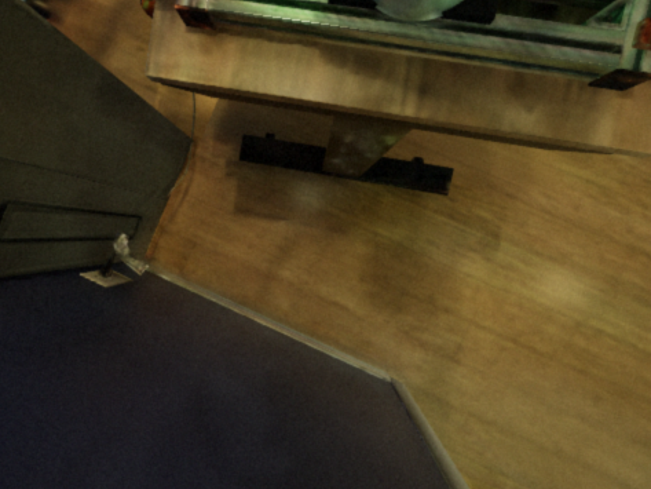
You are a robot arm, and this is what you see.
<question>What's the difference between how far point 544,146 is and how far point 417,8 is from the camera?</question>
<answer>13.0 centimeters behind.</answer>
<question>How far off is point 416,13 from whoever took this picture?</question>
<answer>38.1 centimeters from the camera.</answer>
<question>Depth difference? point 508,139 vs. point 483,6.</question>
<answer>By about 11.1 centimeters.</answer>
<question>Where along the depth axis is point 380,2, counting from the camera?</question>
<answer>About 37.9 centimeters.</answer>
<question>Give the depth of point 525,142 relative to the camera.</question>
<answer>It's about 50.0 centimeters away.</answer>
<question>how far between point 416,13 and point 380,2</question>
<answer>The distance is about 3.8 centimeters.</answer>
